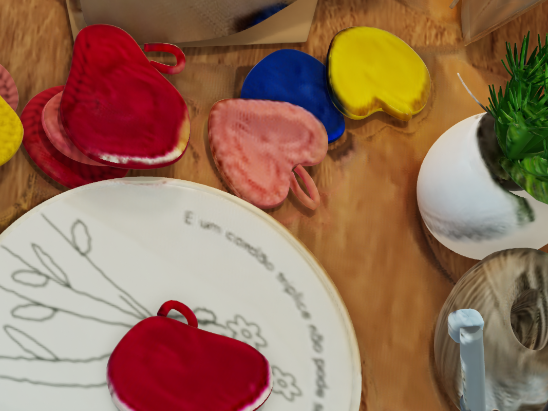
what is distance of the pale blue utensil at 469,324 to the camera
The z-distance from the camera to the pale blue utensil at 469,324 is 46.8 cm.
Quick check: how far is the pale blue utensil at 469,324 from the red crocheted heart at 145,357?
The vector from the pale blue utensil at 469,324 to the red crocheted heart at 145,357 has a length of 22.4 cm.
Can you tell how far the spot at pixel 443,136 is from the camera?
The depth at the spot at pixel 443,136 is 75.7 cm.
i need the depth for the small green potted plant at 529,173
In camera coordinates, the small green potted plant at 529,173 has a depth of 71.7 cm.
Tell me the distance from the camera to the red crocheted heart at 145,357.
The camera sees the red crocheted heart at 145,357 at a depth of 66.7 cm.
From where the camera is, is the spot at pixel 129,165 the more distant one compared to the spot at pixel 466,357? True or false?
True
